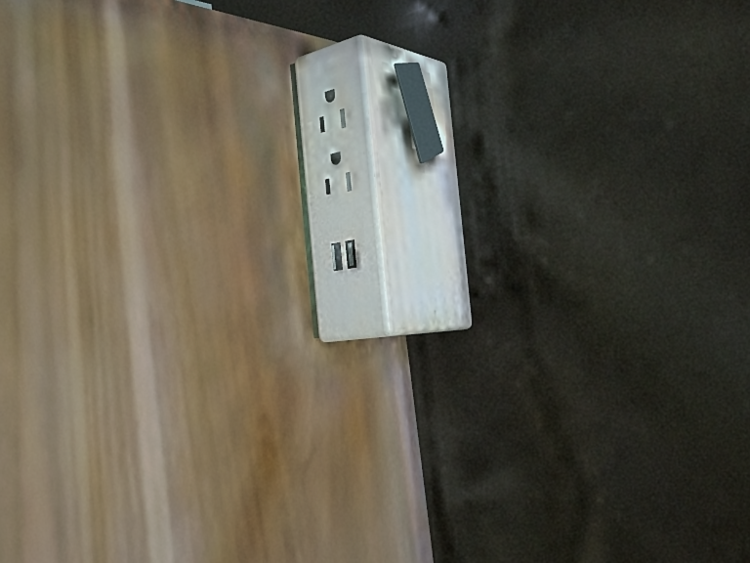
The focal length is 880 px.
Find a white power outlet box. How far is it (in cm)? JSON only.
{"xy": [378, 202], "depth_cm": 39.8}
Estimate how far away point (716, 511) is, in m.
0.409
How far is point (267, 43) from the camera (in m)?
0.421
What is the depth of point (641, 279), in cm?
43.2
